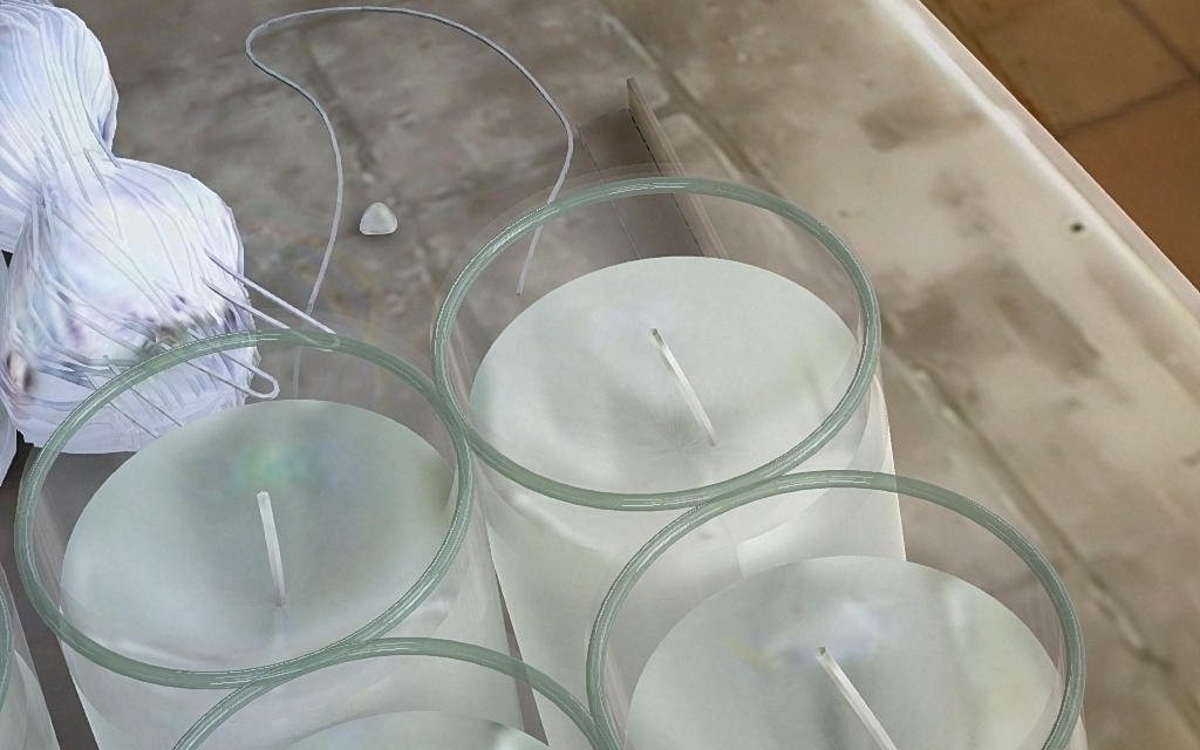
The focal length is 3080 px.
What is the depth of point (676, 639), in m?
0.520
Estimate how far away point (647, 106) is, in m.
0.778
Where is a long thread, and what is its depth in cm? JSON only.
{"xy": [465, 28], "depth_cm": 82.1}
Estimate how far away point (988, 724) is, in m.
0.509
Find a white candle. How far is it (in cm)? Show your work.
Position in the image: (208, 538)
Endpoints: (45, 623), (459, 432)
Size in pixels = sqrt((459 - 45)^2 + (623 - 432)^2) = 456 px
Real size: about 8.1 cm
Distance = focal length * real size / size in pixels = 3080 * 8.1 / 456 = 54.7 cm
